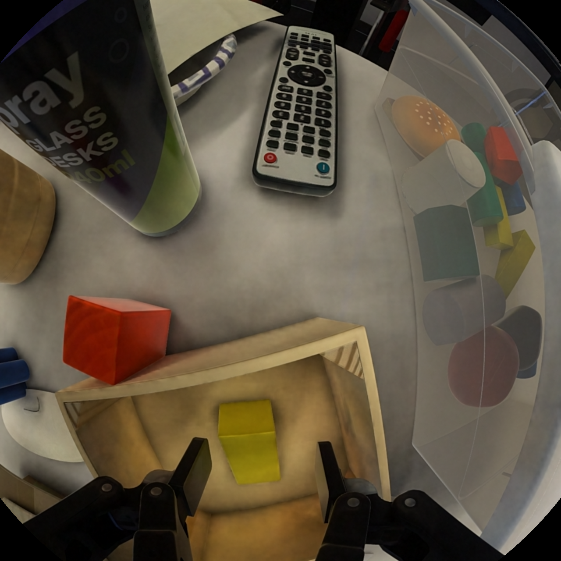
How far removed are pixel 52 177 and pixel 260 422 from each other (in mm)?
243

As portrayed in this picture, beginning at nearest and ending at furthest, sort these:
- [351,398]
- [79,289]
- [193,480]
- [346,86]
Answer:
[193,480], [351,398], [79,289], [346,86]

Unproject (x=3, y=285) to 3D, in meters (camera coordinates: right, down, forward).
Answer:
(-0.243, 0.004, 0.113)

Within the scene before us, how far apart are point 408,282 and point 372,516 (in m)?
0.141

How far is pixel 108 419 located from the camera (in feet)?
0.294

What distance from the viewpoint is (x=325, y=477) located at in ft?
0.233

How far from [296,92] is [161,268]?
0.493 feet

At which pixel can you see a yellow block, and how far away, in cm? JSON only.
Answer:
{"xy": [246, 443], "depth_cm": 10.7}

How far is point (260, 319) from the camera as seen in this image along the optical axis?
13.9cm

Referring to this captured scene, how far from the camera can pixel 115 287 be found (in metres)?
0.130

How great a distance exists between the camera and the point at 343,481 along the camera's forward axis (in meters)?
0.070

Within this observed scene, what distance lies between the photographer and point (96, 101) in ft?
0.110

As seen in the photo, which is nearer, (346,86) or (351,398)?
(351,398)

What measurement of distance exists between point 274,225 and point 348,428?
126 millimetres

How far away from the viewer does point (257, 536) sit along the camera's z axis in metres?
0.092

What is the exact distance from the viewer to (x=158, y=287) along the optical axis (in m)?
0.134

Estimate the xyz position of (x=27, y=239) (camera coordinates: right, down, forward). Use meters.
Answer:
(-0.172, -0.028, 0.100)

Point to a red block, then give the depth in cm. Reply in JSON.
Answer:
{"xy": [132, 332], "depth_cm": 8.5}

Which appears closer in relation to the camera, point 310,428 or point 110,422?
point 110,422

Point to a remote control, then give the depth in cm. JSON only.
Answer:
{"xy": [290, 153], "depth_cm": 13.0}
